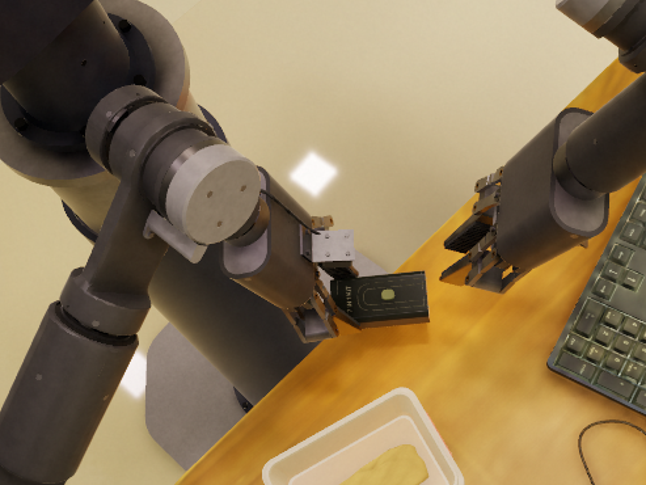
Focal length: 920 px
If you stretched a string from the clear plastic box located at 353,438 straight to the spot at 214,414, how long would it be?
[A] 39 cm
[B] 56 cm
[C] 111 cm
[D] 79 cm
[D]
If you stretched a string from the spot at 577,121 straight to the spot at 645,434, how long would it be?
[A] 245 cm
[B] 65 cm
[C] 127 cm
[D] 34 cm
[D]
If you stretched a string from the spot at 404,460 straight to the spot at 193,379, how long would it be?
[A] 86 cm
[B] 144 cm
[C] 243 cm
[A]
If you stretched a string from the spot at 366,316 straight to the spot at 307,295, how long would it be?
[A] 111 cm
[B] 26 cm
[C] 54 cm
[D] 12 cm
[D]
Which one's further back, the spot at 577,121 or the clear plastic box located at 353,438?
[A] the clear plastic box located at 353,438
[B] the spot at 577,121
[A]
